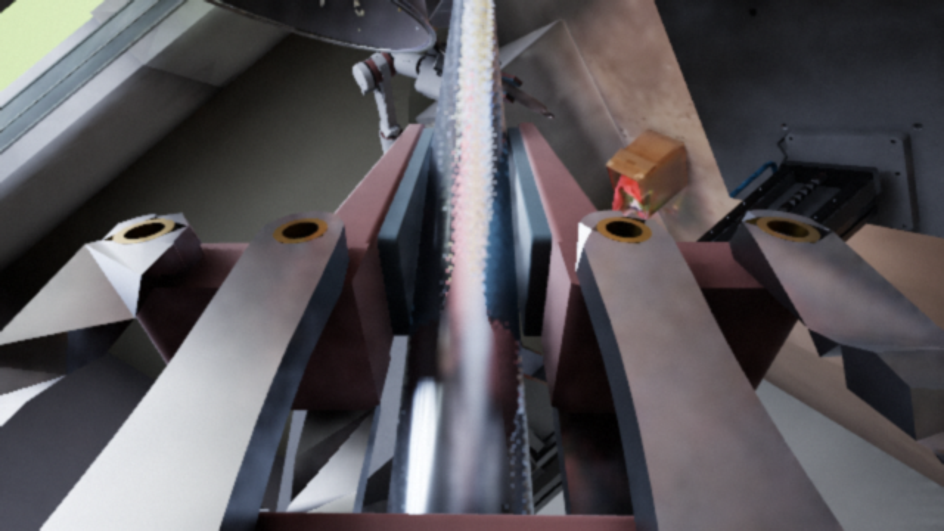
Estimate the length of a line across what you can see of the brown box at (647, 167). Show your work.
True span ≈ 31.5 cm
Opposite edges: (628, 144), (673, 197)
Span in pixels = √((673 - 628)² + (197 - 144)²) = 70 px
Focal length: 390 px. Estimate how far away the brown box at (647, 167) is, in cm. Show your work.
Depth = focal length × true span / span in pixels = 390 × 31.5 / 70 = 175.5 cm
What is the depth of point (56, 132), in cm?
117.9
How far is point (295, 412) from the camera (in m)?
0.637
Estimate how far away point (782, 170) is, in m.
0.718
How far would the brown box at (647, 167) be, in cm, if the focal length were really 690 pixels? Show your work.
Depth = focal length × true span / span in pixels = 690 × 31.5 / 70 = 310.5 cm
